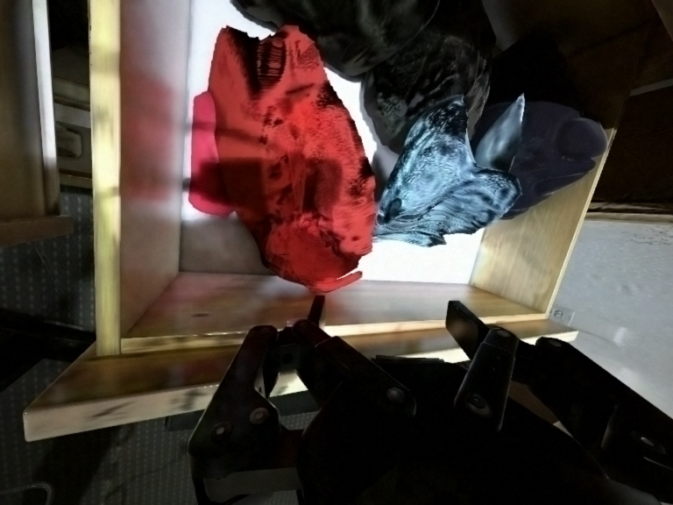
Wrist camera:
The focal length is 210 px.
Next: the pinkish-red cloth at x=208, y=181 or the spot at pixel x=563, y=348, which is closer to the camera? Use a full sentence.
Weighing the pinkish-red cloth at x=208, y=181 against the spot at pixel x=563, y=348 for camera distance, the nearer is the spot at pixel x=563, y=348.
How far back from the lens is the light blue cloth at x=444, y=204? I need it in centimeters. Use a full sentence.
Seen from the camera, the light blue cloth at x=444, y=204 lies at a depth of 28.9 cm.
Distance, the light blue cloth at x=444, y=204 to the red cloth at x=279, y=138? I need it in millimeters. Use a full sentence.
The 3D distance between the light blue cloth at x=444, y=204 and the red cloth at x=279, y=138 comes to 221 mm.
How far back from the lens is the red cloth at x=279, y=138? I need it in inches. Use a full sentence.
The range from the camera to the red cloth at x=279, y=138 is 8.7 in.
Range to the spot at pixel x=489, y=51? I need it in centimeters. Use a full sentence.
The spot at pixel x=489, y=51 sits 26.2 cm from the camera.
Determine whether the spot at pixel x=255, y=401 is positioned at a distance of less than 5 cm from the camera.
no
